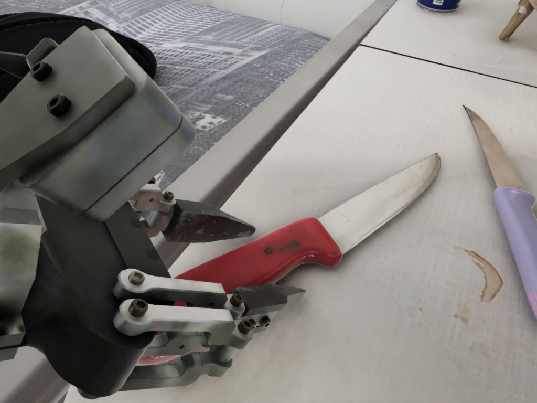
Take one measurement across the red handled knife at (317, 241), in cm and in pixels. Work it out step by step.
Actual size ≈ 3.5 cm
Edges: (306, 217), (329, 266)
Apparent size = √((329 - 306)² + (266 - 217)²) = 54 px
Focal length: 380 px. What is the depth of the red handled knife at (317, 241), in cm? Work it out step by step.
Distance = focal length · actual size / apparent size = 380 · 3.5 / 54 = 24.6 cm
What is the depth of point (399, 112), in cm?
35.4
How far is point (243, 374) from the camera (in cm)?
19.0
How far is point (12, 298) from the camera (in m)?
0.10
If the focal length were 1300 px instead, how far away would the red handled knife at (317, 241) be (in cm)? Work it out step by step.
Distance = focal length · actual size / apparent size = 1300 · 3.5 / 54 = 84.3 cm
